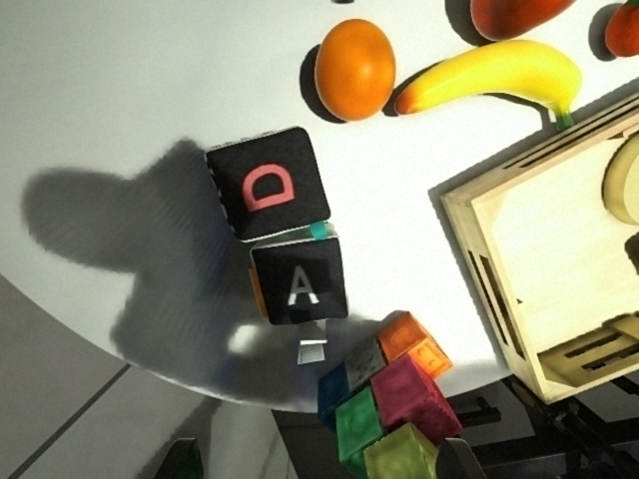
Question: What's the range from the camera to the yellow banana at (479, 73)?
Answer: It's roughly 188 millimetres from the lens.

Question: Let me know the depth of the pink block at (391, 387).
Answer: Close to 222 millimetres.

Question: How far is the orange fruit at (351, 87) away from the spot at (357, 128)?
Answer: Just about 68 millimetres.

